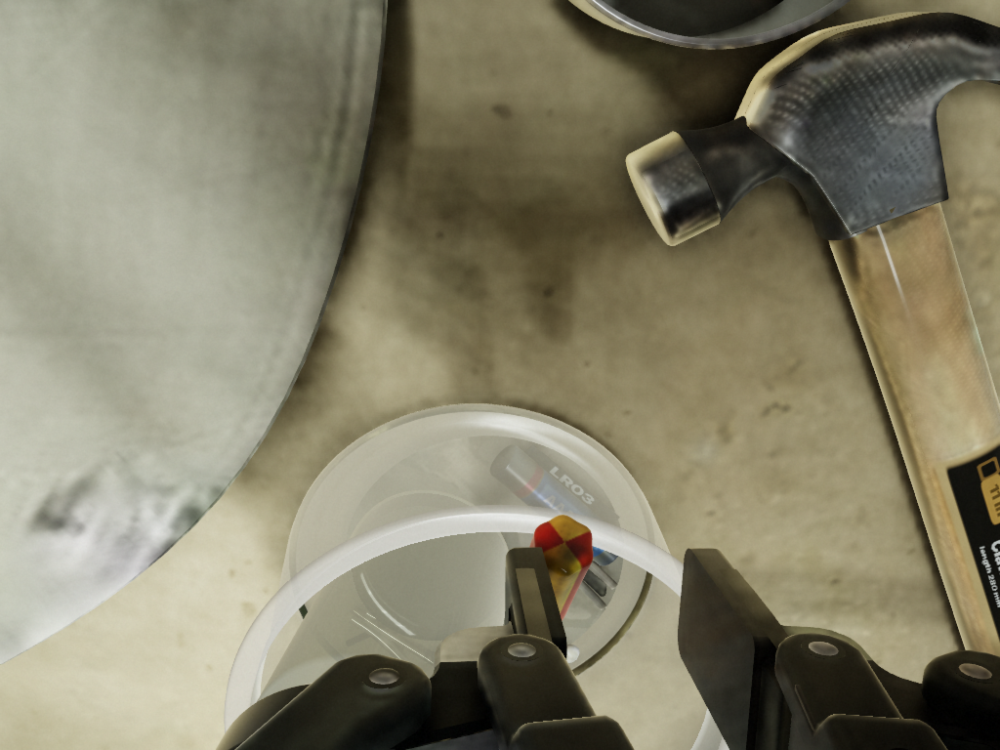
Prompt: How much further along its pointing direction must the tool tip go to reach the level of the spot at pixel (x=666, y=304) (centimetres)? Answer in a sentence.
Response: The approach-axis offset between the TCP and the spot at pixel (x=666, y=304) is 7.5 cm.

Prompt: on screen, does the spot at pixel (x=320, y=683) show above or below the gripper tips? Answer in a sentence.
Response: In the photo, the spot at pixel (x=320, y=683) is below the gripper tips.

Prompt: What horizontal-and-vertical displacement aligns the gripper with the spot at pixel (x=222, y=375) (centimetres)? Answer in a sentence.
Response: To line the gripper up with the spot at pixel (x=222, y=375), it should move 7.5 cm to the left and 3.9 cm up.

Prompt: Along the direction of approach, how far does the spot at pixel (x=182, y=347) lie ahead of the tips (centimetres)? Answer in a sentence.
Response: Measured along the approach axis, the fingertips are short of the spot at pixel (x=182, y=347) by 1.8 cm.

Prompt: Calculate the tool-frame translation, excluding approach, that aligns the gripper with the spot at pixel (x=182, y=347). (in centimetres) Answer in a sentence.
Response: For a straight-on approach to the spot at pixel (x=182, y=347), shift the end effector 8.1 cm to the left and 4.5 cm up.

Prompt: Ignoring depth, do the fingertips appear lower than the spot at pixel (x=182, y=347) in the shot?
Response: Yes.

